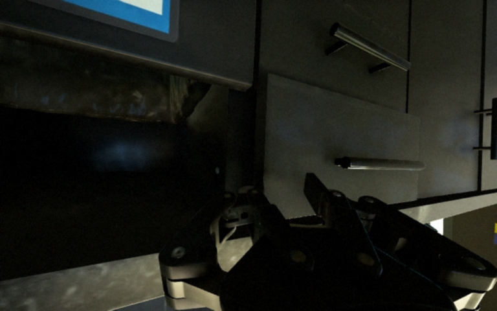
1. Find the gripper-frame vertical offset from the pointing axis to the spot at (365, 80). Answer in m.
Up by 0.100 m.
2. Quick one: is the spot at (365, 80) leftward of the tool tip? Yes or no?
No.
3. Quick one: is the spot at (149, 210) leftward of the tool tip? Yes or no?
Yes.
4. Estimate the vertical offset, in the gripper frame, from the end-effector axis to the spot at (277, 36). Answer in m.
Up by 0.139 m.
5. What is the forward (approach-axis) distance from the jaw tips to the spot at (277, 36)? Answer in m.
Approximately 0.071 m.
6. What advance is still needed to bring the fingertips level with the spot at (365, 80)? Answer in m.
Approximately 0.135 m.
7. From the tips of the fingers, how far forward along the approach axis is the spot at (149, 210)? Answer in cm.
Approximately 3.7 cm.
